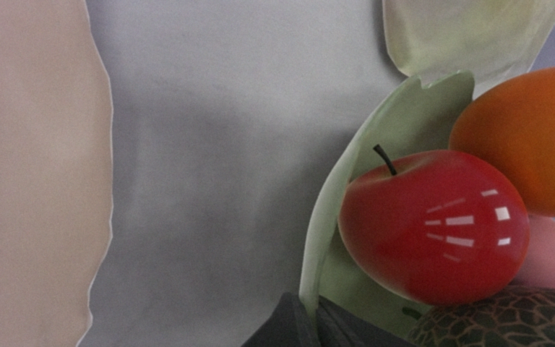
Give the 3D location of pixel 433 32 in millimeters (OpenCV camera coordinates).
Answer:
(112, -102, 152)

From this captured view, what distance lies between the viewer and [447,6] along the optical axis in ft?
0.46

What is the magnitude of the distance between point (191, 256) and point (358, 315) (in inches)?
4.76

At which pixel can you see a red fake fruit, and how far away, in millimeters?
[425,212], 78 millimeters

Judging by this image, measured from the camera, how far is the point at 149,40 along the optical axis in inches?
3.75

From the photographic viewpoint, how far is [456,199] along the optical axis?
0.249 ft

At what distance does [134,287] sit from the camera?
0.09 metres

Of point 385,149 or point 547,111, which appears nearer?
point 547,111

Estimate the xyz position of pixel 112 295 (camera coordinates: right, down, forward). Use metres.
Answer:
(-0.064, 0.048, 0.082)

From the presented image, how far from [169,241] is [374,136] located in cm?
12.2

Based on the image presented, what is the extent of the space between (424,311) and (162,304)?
193mm

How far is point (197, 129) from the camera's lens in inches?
4.07

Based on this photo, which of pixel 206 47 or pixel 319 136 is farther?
pixel 319 136

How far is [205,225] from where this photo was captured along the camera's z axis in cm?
10.2

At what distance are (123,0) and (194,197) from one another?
9.1 centimetres

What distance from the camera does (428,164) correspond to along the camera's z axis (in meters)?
0.09

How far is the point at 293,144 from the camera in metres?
0.13

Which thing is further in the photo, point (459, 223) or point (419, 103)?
point (419, 103)
